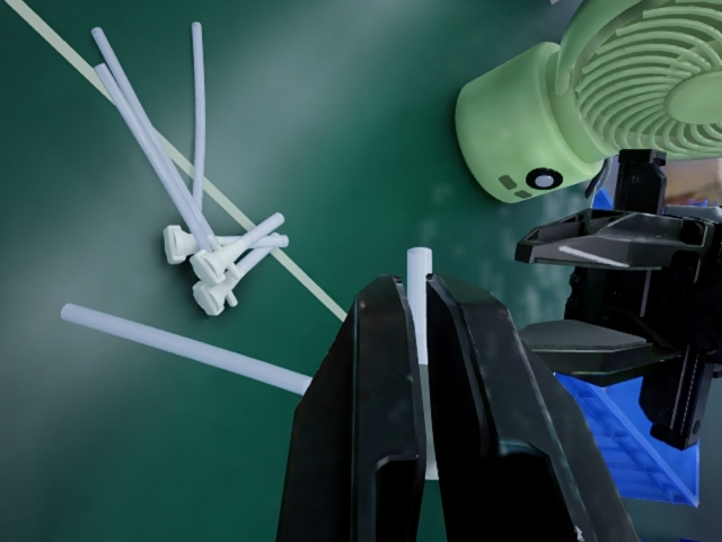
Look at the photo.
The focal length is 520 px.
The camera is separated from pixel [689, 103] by 10.2 inches.
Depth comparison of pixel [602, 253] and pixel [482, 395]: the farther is pixel [602, 253].
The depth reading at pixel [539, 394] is 2.4 inches.
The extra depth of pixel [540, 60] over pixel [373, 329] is 8.8 inches.
